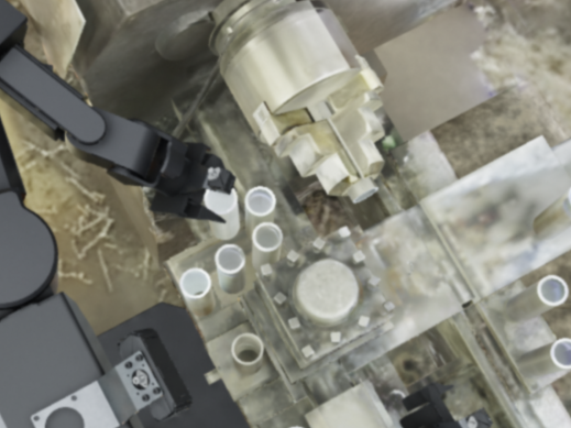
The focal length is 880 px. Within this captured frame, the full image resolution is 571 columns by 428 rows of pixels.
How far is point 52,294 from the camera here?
0.953 m

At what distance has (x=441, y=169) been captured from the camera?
1.506 m

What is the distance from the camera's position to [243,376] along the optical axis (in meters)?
1.382

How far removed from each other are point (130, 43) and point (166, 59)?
0.375 feet

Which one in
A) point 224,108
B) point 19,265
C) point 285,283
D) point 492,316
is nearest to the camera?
point 19,265

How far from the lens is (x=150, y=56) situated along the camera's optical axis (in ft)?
4.546

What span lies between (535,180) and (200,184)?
61.3 cm

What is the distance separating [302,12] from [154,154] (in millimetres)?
348

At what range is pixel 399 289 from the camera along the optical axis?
1.412 metres

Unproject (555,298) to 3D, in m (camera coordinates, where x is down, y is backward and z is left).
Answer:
(0.129, -1.327, -0.410)

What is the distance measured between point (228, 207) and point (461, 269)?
39.3 cm

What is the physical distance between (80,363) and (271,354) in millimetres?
510

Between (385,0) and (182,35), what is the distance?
494 mm

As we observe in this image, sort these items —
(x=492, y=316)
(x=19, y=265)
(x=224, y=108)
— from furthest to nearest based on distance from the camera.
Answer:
(x=224, y=108), (x=492, y=316), (x=19, y=265)

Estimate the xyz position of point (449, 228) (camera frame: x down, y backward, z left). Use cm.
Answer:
(2.3, -142.6, -26.6)

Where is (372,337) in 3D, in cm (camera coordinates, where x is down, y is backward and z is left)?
(19.1, -135.3, -13.5)

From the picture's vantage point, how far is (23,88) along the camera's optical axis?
1.063 m

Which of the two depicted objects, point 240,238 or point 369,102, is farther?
point 240,238

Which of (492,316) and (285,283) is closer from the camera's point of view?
(285,283)

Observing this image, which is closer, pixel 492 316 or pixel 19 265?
pixel 19 265

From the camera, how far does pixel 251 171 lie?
5.003 ft

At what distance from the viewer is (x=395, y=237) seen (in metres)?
1.435

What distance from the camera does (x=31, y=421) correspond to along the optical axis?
2.918ft
